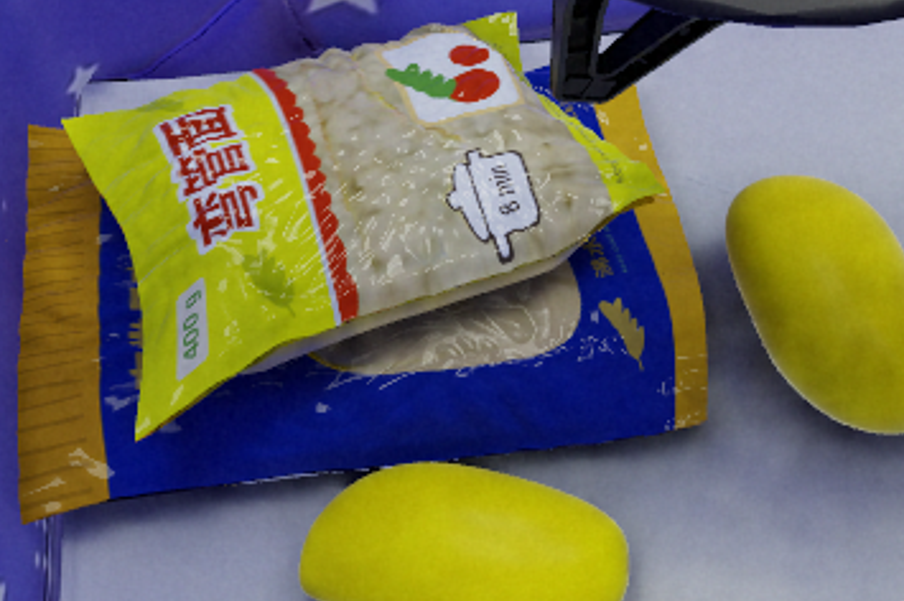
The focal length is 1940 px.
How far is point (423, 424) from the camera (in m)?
0.72
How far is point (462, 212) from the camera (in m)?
0.70
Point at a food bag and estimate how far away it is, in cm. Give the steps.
Pixel: (380, 169)
Endpoints: (135, 270), (610, 144)
Size in pixels = sqrt((610 - 135)^2 + (270 - 144)^2) = 491 px
Actual size: about 18.4 cm
Distance from the camera = focal length * actual size / size in pixels = 1940 * 18.4 / 491 = 72.7 cm
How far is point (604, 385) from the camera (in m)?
0.72
